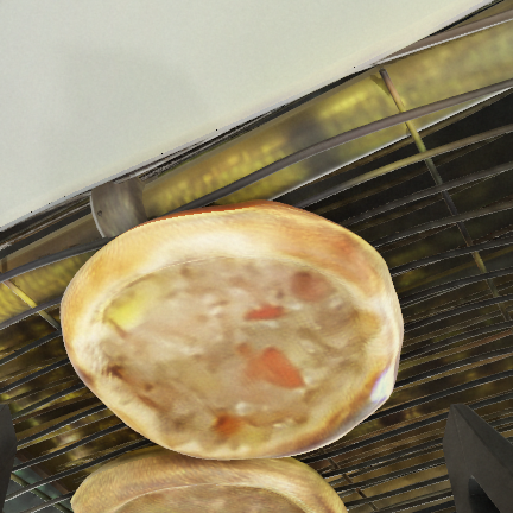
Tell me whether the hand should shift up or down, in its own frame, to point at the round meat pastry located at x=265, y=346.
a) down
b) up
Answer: a
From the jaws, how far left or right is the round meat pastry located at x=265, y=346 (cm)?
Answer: 1.0 cm right
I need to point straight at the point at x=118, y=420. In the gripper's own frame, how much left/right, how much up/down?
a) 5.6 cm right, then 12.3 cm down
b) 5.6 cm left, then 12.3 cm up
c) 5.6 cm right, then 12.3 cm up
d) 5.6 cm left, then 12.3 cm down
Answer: d
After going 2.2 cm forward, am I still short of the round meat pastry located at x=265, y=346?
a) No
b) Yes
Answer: b
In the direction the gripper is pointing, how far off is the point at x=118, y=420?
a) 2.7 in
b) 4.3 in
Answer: b
